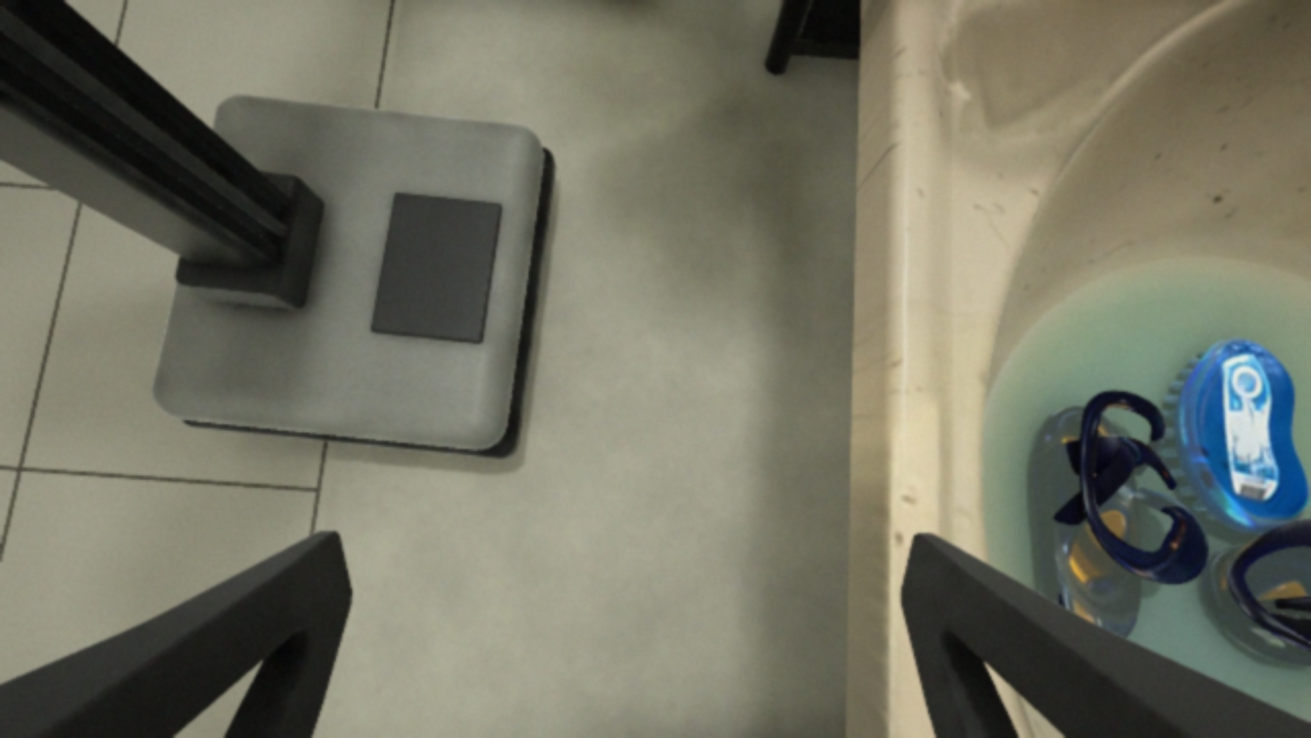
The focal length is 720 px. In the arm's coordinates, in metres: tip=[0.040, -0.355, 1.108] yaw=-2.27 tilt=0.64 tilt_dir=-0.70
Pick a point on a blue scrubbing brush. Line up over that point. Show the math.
Blue scrubbing brush: pixel (1230, 402)
Spot straight below the gripper: (633, 504)
Error right in the picture ≈ 0.335 m
Error up in the picture ≈ 0.063 m
Picture right, in the arm's axes = (cos(yaw), sin(yaw)) = (cos(-2.27), sin(-2.27)) = (-0.644, -0.765)
Picture up, in the arm's axes = (-sin(yaw), cos(yaw)) = (0.765, -0.644)
Move = error right × picture right + error up × picture up = 0.335 × (-0.644, -0.765) + 0.063 × (0.765, -0.644) = (-0.168, -0.297) m
Target = tip + move = (0.040, -0.355) + (-0.168, -0.297) = (-0.128, -0.652) m
Distance to move = √((-0.168)² + (-0.297)²) = 0.341 m
Lined up before moving (within 0.02 m)? 0.341 ≥ 0.02, so no
